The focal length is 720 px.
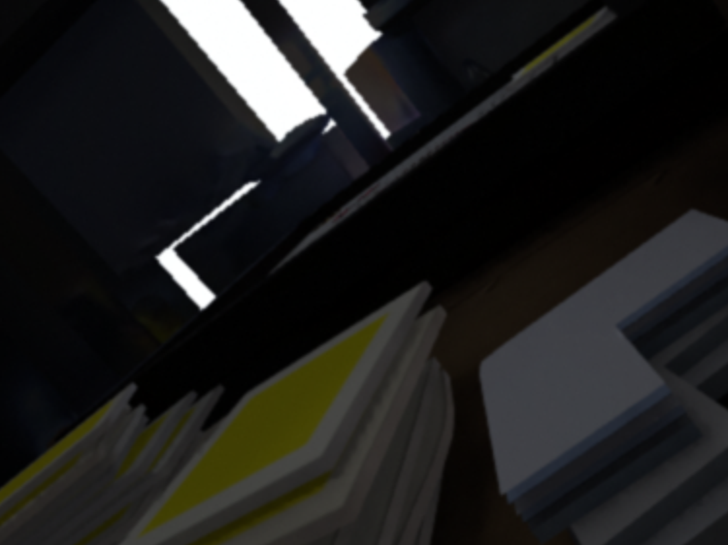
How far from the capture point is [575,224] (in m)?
0.35

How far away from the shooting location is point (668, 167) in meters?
0.32

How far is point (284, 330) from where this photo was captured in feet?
1.42

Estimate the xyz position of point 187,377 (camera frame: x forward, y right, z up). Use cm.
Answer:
(46.4, -11.0, -6.6)

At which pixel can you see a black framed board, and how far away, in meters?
(466,158), 0.363 meters

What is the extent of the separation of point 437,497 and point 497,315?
11.8 centimetres

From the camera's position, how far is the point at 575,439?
0.14 m

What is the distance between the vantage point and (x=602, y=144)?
35.5 centimetres

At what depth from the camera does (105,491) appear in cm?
34.4

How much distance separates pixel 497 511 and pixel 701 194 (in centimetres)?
15.6

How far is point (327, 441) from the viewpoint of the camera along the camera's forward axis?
0.18 metres

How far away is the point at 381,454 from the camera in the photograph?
17.7cm

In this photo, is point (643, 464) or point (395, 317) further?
point (395, 317)

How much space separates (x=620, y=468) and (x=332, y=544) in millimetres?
76

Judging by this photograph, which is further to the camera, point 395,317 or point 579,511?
point 395,317

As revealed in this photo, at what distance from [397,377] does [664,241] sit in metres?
0.08

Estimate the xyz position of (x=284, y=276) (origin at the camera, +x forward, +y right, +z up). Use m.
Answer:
(0.418, -0.045, -0.002)

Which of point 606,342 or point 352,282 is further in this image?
point 352,282
